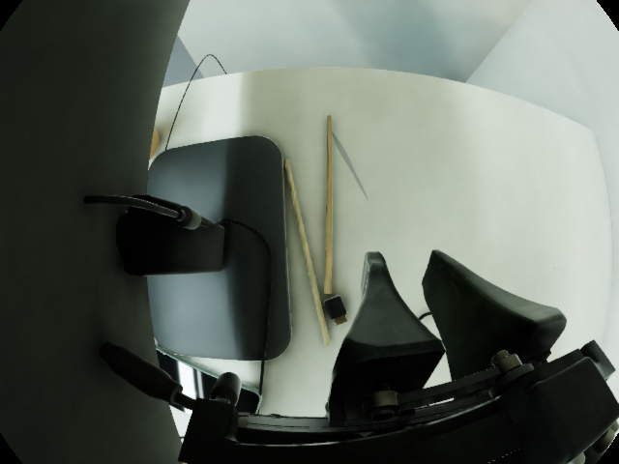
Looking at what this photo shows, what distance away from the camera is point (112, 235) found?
10.8cm

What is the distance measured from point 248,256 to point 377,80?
0.812ft

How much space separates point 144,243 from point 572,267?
0.497m

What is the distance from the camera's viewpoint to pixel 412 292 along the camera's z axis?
0.238 m

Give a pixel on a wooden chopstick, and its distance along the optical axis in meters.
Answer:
[329, 145], 0.247 meters

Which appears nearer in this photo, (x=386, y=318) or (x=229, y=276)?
(x=386, y=318)

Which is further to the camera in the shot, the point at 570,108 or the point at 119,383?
the point at 570,108

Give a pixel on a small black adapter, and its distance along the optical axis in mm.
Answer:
(338, 306), 229 mm

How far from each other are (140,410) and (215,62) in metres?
1.032

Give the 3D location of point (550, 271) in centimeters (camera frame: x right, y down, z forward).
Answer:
(33.0, 5.4, 23.3)

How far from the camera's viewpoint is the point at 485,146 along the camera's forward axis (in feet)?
0.818

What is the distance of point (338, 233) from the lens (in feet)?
0.802

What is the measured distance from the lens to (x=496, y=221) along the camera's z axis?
241 millimetres

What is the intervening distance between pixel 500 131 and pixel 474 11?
0.559 meters

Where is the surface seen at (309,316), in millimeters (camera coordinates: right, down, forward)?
(0, 82, 238)

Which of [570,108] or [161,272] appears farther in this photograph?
[570,108]

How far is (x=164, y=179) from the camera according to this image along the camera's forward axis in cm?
24.1

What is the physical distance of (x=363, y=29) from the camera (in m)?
0.598

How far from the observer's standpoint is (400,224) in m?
0.244
